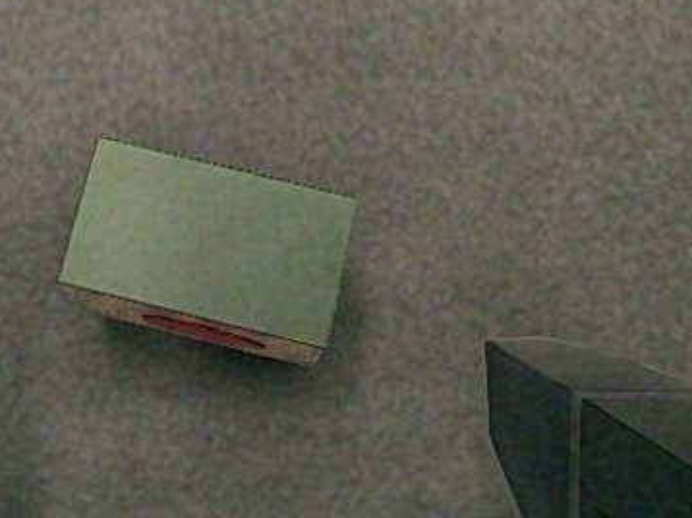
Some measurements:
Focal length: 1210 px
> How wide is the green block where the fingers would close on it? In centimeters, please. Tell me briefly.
The estimated width of the green block is 3.6 centimetres.
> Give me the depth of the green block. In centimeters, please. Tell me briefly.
From the viewpoint of this photo, the green block is 15.7 centimetres away.
